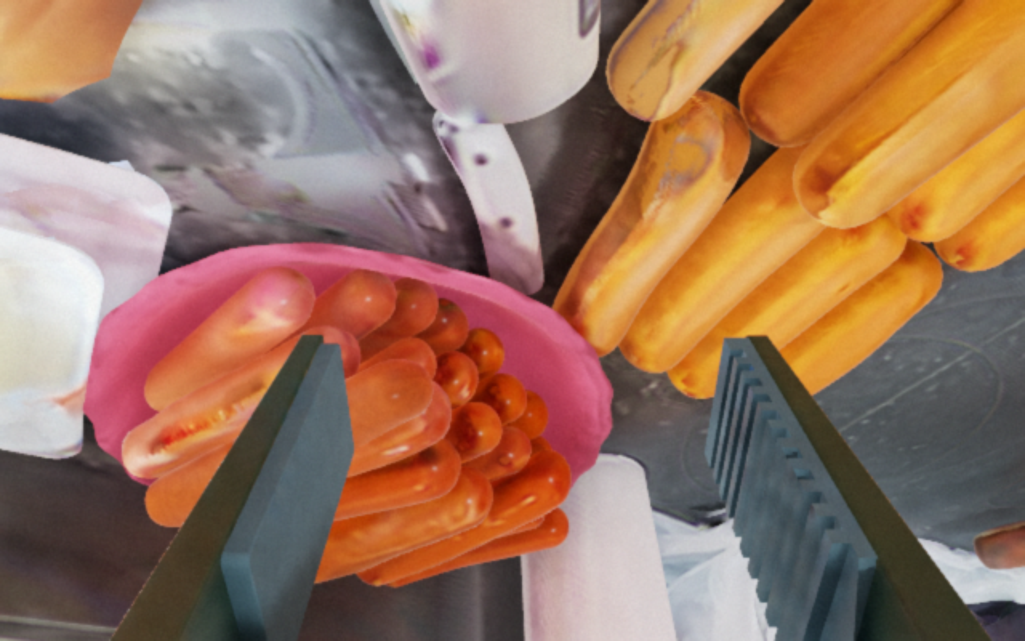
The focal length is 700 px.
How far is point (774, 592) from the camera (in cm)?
9.2
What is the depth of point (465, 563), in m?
0.365
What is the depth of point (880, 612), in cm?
7.3
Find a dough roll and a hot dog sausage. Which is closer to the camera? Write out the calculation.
Dough roll: at (875, 151), depth ≈ 19.4 cm
Hot dog sausage: at (410, 390), depth ≈ 22.8 cm
Comparison: 19.4 < 22.8
Closer: dough roll
